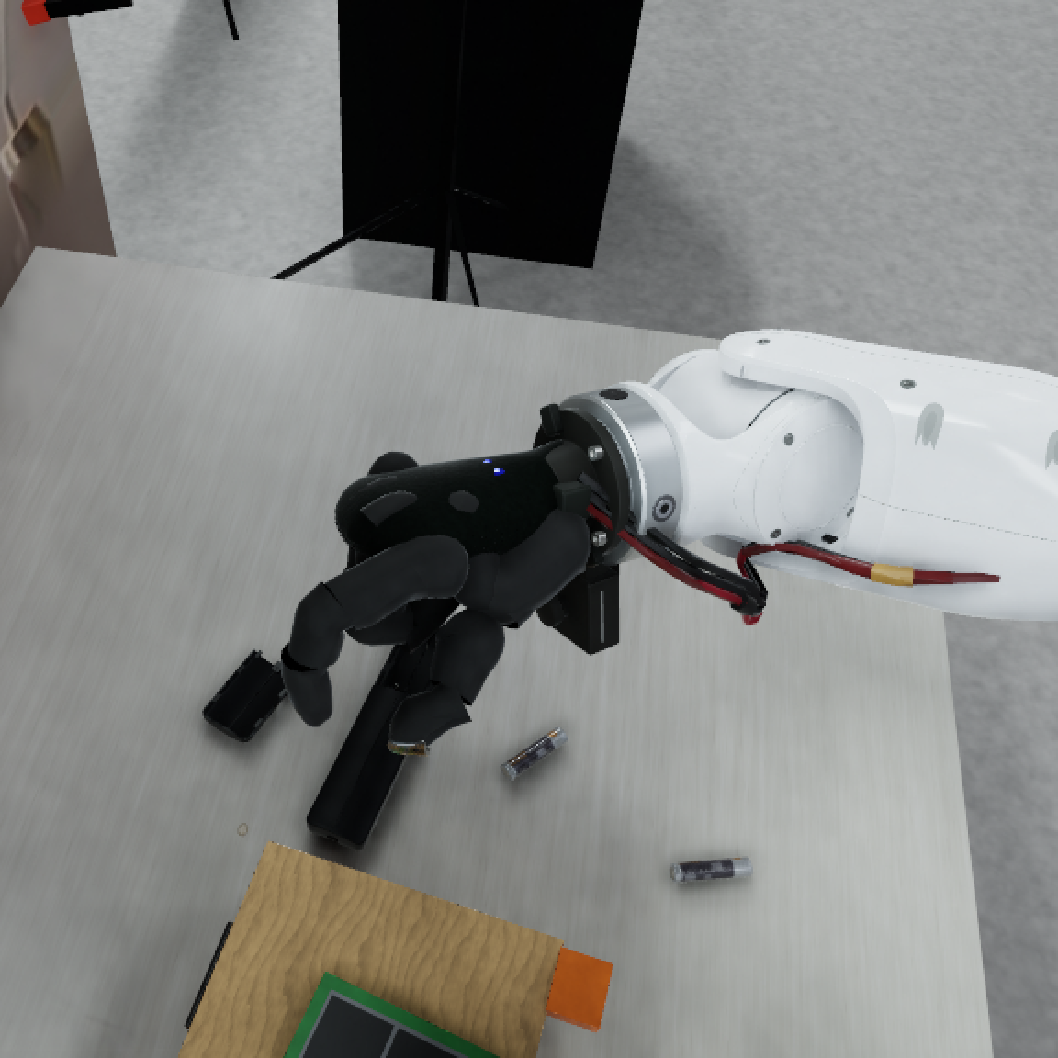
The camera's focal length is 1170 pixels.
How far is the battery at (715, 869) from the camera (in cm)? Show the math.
Real size ≈ 4.5 cm
Endpoints: (670, 873), (752, 866)
Apparent size = sqrt((752 - 670)^2 + (873 - 866)^2) = 82 px
Distance from the camera = focal length * real size / apparent size = 1170 * 4.5 / 82 = 64.2 cm
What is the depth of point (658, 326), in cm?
197.8
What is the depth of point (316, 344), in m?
0.89
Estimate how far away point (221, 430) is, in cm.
83.9
